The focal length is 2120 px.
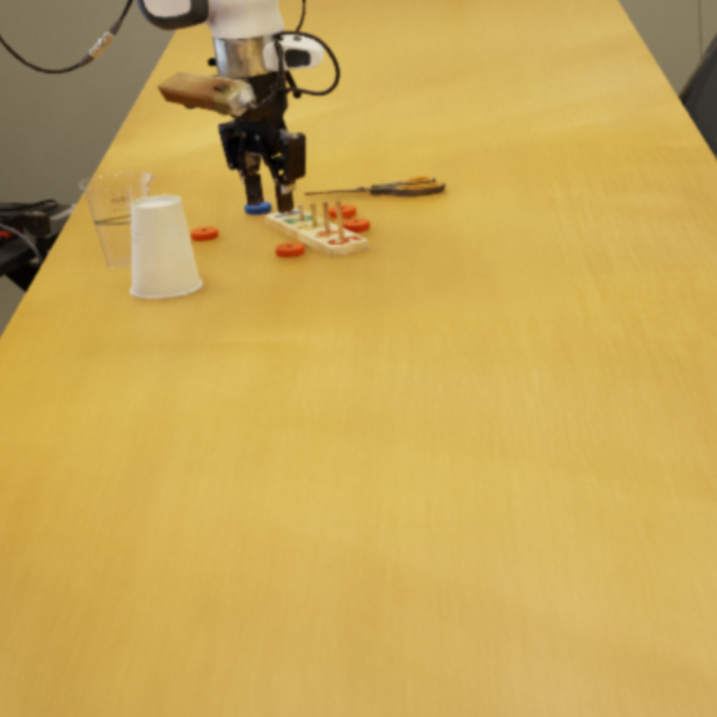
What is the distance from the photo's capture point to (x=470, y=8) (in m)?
4.35

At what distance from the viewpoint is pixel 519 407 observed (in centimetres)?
207.6

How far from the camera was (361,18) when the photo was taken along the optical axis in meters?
4.34

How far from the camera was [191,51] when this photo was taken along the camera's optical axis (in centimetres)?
413.7

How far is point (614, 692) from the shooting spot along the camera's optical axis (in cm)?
150.5

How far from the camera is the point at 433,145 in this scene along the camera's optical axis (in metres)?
3.19

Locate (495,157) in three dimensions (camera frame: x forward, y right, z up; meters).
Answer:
(3.084, 0.200, 0.293)

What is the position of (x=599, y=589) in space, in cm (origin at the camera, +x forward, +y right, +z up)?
(166.8, 19.0, -18.2)

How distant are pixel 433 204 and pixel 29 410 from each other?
836mm

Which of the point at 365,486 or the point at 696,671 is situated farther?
the point at 365,486

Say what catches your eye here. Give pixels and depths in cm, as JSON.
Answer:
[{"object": "white paper cup", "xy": [157, 272], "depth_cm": 253.0}, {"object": "wooden number peg board", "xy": [306, 224], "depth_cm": 276.1}]

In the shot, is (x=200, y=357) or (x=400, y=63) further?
(x=400, y=63)

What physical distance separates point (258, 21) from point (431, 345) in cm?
49.4

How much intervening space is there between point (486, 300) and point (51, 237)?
2.842 feet

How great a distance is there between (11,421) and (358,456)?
39.8cm

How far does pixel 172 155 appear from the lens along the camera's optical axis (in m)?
3.27

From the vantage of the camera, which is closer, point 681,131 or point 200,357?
point 200,357

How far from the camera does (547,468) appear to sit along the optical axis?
6.294ft
